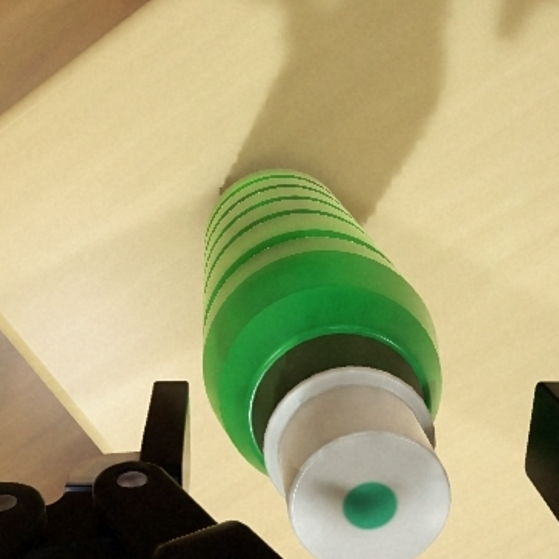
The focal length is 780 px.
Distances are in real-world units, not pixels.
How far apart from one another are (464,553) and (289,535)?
91mm

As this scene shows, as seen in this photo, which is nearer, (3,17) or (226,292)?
(226,292)

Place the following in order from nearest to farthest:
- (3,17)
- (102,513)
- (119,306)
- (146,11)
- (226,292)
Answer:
(102,513)
(226,292)
(146,11)
(119,306)
(3,17)

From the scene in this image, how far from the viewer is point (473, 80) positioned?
0.336 m

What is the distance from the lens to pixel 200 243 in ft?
1.128

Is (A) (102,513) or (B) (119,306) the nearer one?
(A) (102,513)

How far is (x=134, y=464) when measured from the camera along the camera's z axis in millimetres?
117

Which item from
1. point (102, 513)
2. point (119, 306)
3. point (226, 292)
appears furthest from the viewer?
point (119, 306)

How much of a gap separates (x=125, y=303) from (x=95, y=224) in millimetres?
38

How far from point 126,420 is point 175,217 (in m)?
0.102

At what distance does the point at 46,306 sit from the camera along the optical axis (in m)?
0.345

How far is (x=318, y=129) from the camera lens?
1.099 ft

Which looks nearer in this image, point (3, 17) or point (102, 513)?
point (102, 513)

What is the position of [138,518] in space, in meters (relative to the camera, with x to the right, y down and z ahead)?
(-0.019, 0.033, 0.103)

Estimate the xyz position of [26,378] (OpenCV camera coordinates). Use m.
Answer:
(-0.275, 0.108, 0.822)

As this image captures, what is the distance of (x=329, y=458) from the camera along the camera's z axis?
139 mm

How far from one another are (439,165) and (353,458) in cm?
22.7

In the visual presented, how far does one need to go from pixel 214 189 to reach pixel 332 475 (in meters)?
0.215

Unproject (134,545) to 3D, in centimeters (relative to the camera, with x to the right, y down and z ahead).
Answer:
(-1.9, 3.5, 10.0)

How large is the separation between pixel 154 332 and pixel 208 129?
0.310ft

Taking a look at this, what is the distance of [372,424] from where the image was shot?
141mm

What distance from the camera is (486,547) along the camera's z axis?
1.322 feet

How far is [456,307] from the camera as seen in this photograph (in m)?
0.364
